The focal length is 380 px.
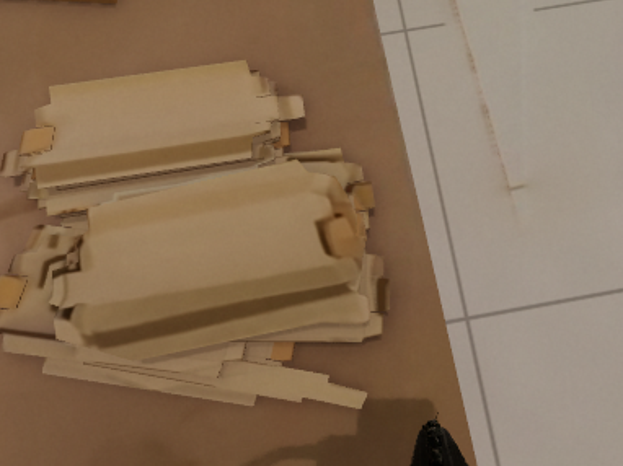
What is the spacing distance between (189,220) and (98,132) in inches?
3.82

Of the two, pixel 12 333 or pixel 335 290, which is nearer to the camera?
pixel 335 290

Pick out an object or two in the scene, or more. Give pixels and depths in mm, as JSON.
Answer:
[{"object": "flat blank", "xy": [155, 383], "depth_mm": 258}, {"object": "cardboard blank", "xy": [276, 274], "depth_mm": 237}]

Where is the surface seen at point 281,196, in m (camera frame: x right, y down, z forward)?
(-0.012, -0.024, 0.243)

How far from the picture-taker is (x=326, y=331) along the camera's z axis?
0.743 feet

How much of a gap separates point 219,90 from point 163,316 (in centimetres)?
15.3

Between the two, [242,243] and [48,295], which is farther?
[48,295]

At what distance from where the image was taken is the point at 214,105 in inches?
11.09

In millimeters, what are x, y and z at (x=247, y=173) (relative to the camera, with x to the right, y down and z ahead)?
(-33, -38, 251)

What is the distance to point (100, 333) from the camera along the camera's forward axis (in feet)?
0.81

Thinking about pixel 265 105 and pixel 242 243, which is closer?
pixel 242 243

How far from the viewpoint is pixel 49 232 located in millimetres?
299

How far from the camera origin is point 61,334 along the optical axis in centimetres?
25.2

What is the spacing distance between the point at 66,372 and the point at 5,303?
0.06 metres

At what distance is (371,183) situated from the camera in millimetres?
245

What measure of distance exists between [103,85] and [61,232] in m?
0.10

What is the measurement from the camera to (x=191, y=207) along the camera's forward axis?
25.5cm

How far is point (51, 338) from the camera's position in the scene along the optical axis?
0.896 feet
